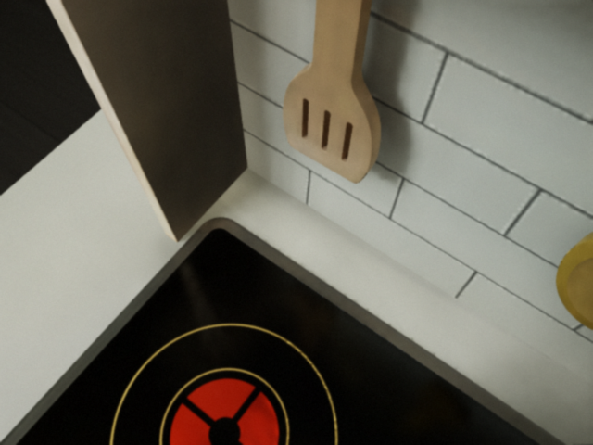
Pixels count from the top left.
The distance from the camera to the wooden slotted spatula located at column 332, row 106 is 19.3 centimeters.
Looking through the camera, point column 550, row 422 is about 26.0 centimeters away.
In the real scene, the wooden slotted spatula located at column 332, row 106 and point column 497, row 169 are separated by 6.6 centimeters, point to point.
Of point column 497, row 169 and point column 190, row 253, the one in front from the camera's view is point column 497, row 169.
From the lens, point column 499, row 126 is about 18.3 centimeters away.
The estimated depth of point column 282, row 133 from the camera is 27.5 centimeters.
